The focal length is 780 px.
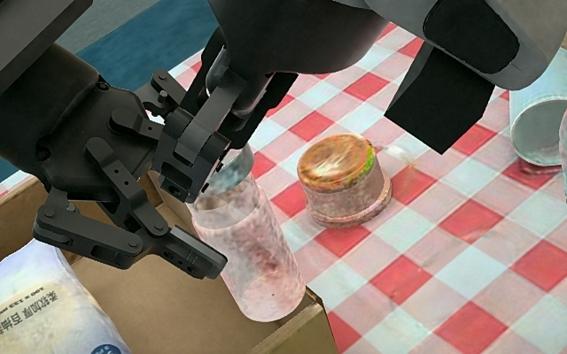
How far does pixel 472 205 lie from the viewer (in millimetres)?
686

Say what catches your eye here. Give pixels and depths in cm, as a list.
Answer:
- jar [353, 212]: 71.1 cm
- cylindrical container [276, 279]: 46.9 cm

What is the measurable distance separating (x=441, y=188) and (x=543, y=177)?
0.090 metres

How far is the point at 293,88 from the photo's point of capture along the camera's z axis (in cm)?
92.4

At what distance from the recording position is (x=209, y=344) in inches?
26.14

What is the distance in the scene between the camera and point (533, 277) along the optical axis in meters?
0.608

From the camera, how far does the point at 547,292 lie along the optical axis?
1.945ft

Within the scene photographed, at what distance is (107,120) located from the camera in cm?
46.3

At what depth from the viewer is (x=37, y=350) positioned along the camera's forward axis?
590 millimetres

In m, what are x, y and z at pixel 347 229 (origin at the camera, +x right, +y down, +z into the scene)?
(0.059, 0.049, 0.716)

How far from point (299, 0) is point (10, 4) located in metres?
0.198

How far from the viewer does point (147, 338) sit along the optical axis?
0.694m

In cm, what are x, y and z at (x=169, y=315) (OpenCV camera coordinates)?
(-10.4, 12.6, 70.6)

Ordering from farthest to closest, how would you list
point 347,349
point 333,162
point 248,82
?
point 333,162, point 347,349, point 248,82

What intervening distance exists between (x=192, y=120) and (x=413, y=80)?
8.8cm

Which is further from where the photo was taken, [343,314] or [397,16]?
[343,314]

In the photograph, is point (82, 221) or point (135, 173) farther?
point (135, 173)

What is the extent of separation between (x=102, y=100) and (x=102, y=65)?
0.701 m
